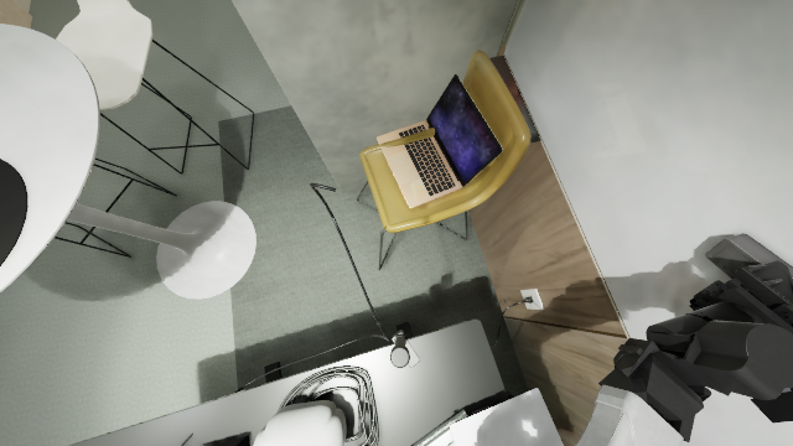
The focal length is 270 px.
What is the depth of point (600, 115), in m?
0.62
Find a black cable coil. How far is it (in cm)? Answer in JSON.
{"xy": [321, 377], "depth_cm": 60.5}
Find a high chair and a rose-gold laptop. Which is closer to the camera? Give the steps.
High chair: pixel (120, 73), depth ≈ 110.7 cm
Rose-gold laptop: pixel (435, 179), depth ≈ 96.8 cm
Depths: 96.8 < 110.7
Closer to the camera: rose-gold laptop
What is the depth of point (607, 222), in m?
0.67
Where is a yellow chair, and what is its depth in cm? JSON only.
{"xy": [492, 88], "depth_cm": 79.0}
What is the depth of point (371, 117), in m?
1.12
